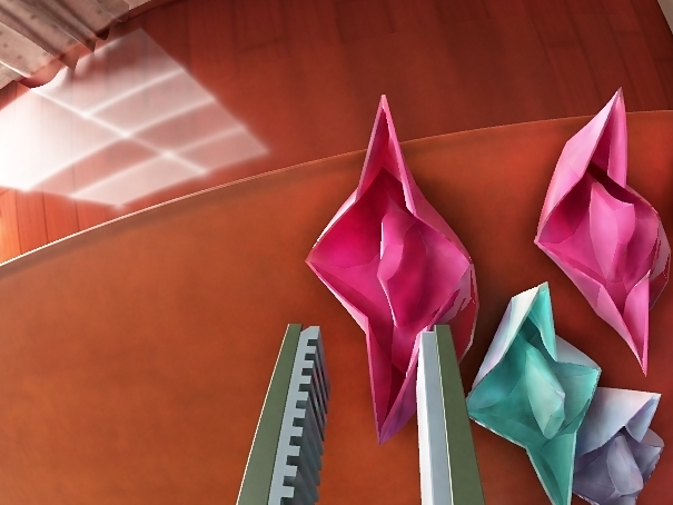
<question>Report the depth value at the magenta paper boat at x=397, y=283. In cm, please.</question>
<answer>9.4</answer>
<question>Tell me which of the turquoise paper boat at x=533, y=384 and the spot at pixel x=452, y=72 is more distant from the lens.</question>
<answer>spot at pixel x=452, y=72</answer>
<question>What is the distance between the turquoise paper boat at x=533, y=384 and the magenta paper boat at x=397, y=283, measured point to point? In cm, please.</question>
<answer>5.1</answer>
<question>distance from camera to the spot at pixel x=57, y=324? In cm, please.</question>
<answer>12.5</answer>
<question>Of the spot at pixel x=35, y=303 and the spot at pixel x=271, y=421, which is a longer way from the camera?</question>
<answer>spot at pixel x=35, y=303</answer>
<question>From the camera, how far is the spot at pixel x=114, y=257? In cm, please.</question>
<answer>12.3</answer>
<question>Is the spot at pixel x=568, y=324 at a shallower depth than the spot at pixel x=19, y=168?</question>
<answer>yes</answer>
